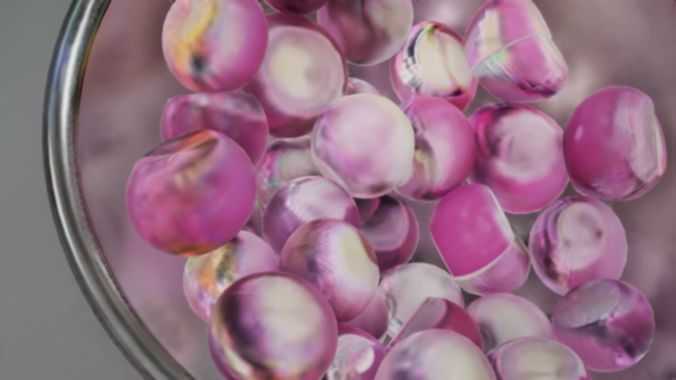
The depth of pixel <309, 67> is 660 millimetres.
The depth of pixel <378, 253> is 662 millimetres.
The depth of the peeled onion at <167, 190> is 576 millimetres.
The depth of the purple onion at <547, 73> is 682 millimetres.
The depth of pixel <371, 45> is 683 millimetres.
